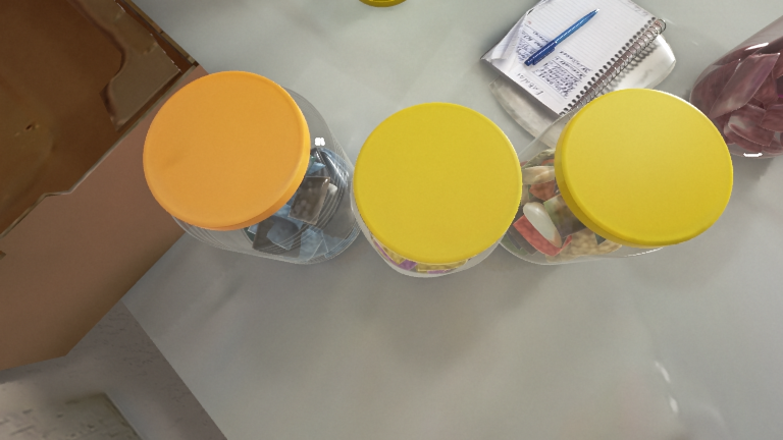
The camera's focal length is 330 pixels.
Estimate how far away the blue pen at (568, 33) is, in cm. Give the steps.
Real size ≈ 12.6 cm
Endpoints: (526, 65), (597, 12)
Apparent size = √((597 - 526)² + (65 - 12)²) = 89 px
Distance = focal length · real size / apparent size = 330 · 12.6 / 89 = 46.7 cm
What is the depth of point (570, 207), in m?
0.239
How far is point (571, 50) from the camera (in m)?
0.445
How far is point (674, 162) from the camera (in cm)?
23.2
